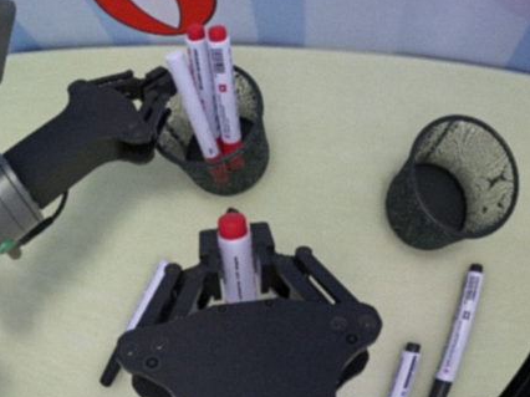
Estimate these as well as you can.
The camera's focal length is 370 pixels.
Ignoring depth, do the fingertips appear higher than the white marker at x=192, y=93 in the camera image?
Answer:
No.
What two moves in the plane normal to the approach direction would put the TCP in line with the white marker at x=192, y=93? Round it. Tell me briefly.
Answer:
Roughly 1 in to the left and 1 in up.
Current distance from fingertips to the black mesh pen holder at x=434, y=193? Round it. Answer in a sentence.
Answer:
It's 9 in.
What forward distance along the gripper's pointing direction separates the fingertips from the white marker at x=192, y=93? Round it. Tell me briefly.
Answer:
5 in in the pointing direction.
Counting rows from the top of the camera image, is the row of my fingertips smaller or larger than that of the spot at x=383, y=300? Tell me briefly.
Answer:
The row number is smaller for the fingertips.
